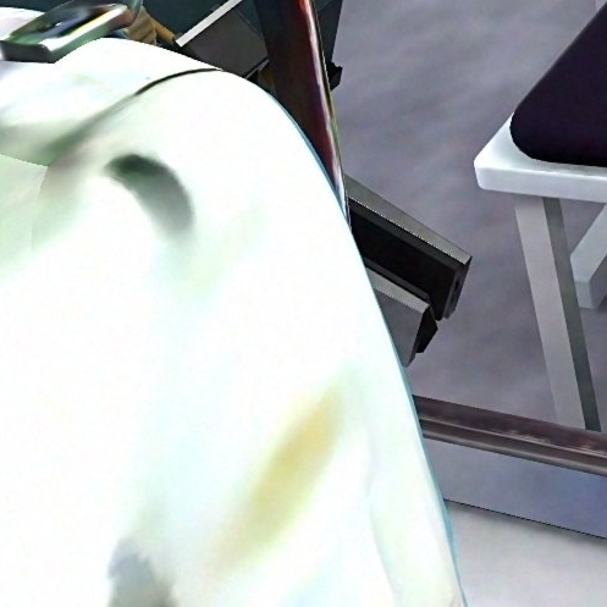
Question: whats closer to the camera the spot at pixel x=45, y=220 or the spot at pixel x=446, y=596
Answer: spot at pixel x=45, y=220

Question: How far is the spot at pixel x=417, y=520 from the spot at pixel x=446, y=596? Give it in cm. Number only.
Answer: 1.6

Question: How far is the spot at pixel x=253, y=351 away from the spot at pixel x=45, y=220? Give it in cm. Number only.
Answer: 2.9

Question: camera to the spot at pixel x=417, y=520 distance pls
Give it in cm. Number only.
Answer: 19.6

